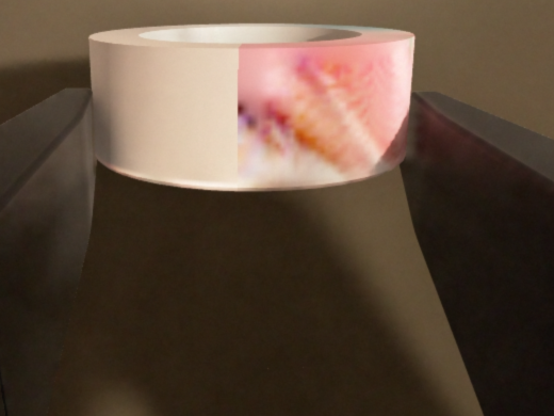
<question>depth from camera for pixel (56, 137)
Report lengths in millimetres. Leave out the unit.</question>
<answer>85</answer>
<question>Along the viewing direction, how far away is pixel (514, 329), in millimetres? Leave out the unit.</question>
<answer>87</answer>
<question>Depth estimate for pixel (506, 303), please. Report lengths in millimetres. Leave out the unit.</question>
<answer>88</answer>
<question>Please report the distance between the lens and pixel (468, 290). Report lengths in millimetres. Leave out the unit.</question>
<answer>96</answer>
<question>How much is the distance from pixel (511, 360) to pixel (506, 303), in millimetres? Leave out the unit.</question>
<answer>6</answer>
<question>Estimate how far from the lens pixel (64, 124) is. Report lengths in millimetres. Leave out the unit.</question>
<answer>89</answer>
